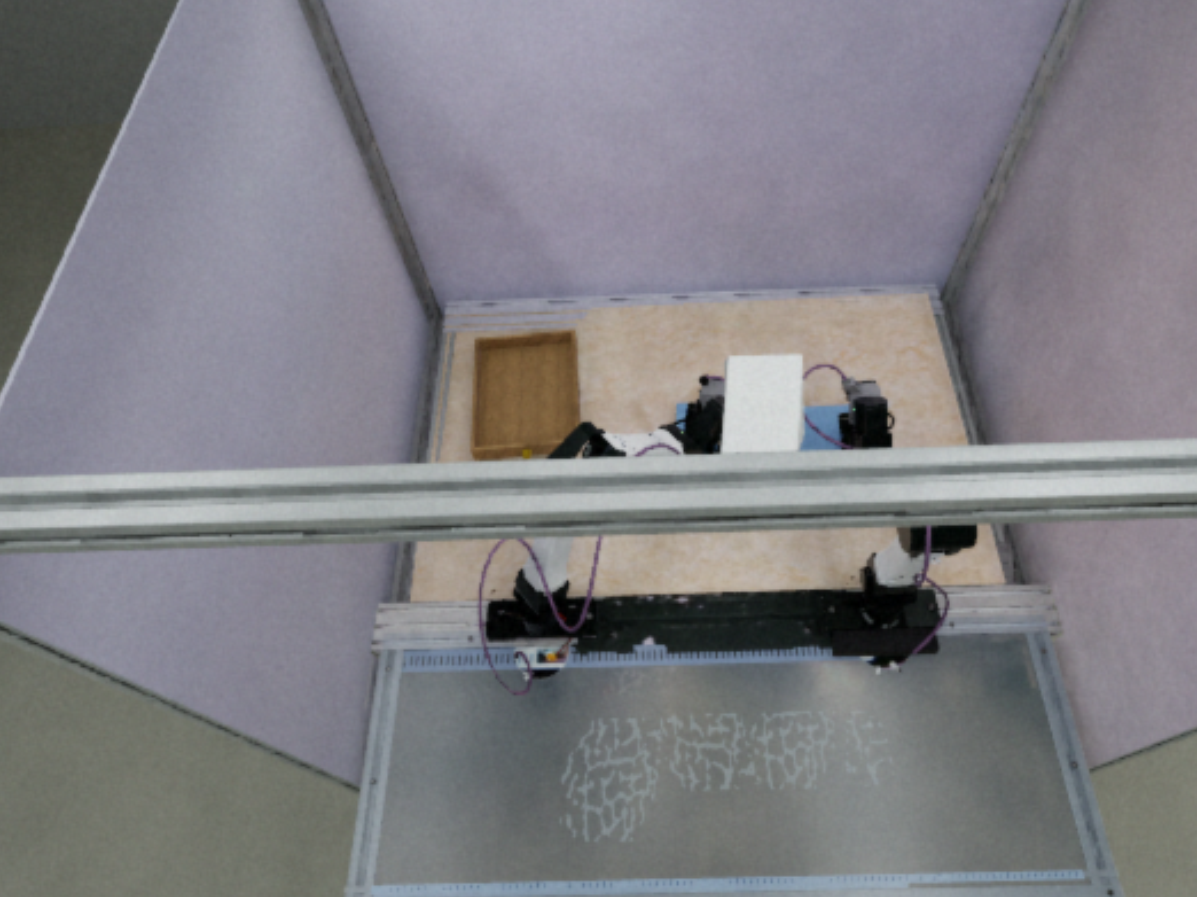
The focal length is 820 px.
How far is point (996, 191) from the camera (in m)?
1.636
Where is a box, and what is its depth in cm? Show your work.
Position in the image: (530, 379)
Opposite edges: (472, 397), (579, 392)
Apparent size = √((579 - 472)² + (397 - 392)²) = 107 px
Real size ≈ 23.3 cm
Depth = focal length × real size / apparent size = 820 × 23.3 / 107 = 178.6 cm
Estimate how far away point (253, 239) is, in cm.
110.5
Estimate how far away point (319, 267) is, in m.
1.324
